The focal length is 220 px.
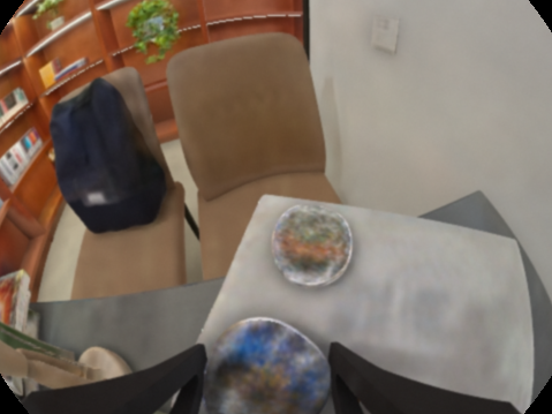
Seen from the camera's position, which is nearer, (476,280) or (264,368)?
(264,368)

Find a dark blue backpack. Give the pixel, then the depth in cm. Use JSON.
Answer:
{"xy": [92, 168], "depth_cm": 46.2}

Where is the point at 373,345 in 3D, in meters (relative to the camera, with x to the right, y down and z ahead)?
(0.049, 0.070, 0.090)

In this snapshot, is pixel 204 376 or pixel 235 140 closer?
pixel 204 376

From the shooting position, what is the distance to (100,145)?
442mm

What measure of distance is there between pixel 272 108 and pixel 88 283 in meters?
0.79

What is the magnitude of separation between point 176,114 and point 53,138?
1.435 feet

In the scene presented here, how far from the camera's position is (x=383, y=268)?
0.12 m

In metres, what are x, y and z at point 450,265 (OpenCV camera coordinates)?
(0.112, 0.038, 0.110)

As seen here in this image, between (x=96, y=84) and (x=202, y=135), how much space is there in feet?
1.12

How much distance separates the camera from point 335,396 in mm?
63

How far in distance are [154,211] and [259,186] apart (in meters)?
0.34

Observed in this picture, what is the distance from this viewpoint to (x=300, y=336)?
0.09 meters

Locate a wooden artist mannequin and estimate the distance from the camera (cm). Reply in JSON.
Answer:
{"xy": [107, 368], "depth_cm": 12.2}

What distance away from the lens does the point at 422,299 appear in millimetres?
101

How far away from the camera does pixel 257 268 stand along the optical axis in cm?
12.3

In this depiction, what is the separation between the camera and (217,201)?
676 mm

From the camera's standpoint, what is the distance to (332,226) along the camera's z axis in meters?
0.13

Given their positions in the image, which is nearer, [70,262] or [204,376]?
[204,376]
